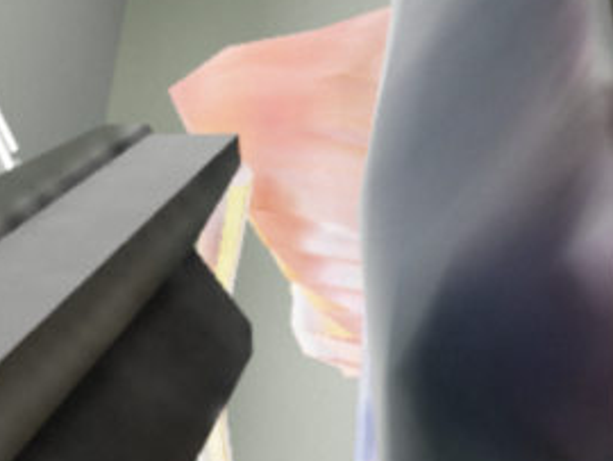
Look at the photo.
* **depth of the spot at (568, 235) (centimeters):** 10
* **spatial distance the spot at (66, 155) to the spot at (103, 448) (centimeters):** 3
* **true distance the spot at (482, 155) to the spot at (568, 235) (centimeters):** 3
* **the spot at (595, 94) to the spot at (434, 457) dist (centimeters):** 3
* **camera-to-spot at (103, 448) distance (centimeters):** 8
